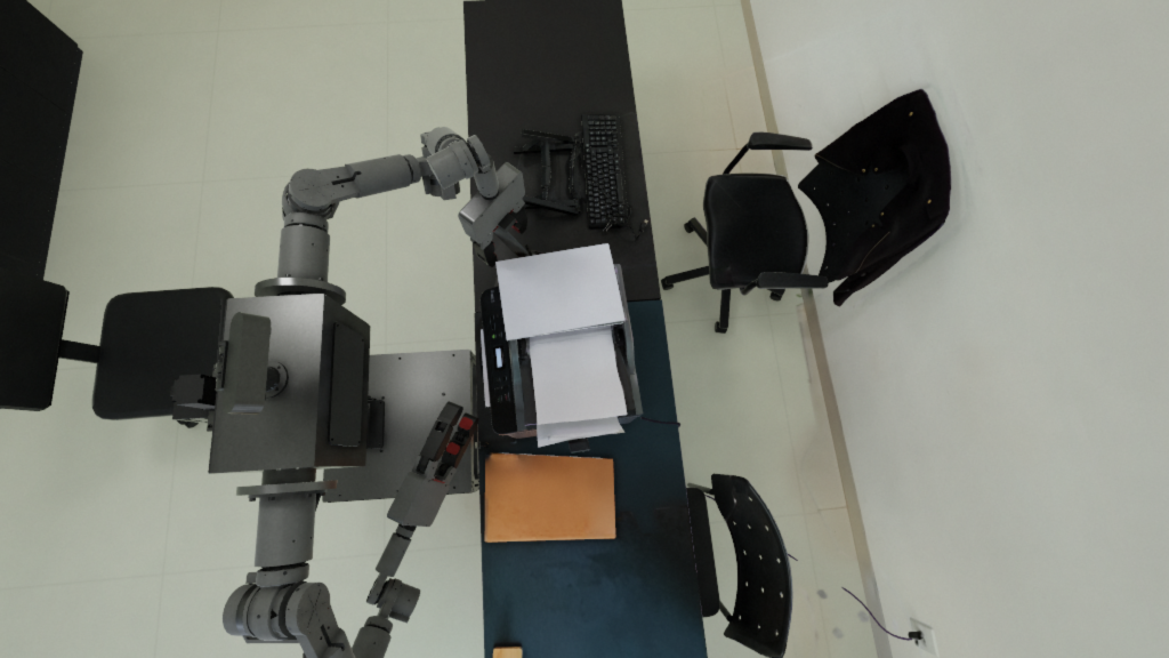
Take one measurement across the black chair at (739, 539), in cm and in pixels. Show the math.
Actual size ≈ 48.4 cm
Edges: (731, 475), (754, 650)
Size in the image = √((754 − 731)² + (650 − 475)²) = 177 px
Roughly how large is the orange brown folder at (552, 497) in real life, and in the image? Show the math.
Actual size ≈ 36.7 cm
Edges: (485, 497), (613, 497)
Size in the image = 613 − 485 = 128 px
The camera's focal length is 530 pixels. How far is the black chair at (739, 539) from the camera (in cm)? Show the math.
Distance = focal length × actual size / size in the image = 530 × 48.4 / 177 = 144.9 cm
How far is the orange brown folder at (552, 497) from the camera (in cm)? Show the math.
Distance = focal length × actual size / size in the image = 530 × 36.7 / 128 = 152.0 cm
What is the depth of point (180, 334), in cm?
189.2
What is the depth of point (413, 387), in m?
1.949
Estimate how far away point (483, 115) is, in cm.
185.0
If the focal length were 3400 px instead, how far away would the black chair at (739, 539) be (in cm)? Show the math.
Distance = focal length × actual size / size in the image = 3400 × 48.4 / 177 = 929.7 cm
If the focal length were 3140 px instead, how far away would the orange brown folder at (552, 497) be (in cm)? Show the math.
Distance = focal length × actual size / size in the image = 3140 × 36.7 / 128 = 900.3 cm
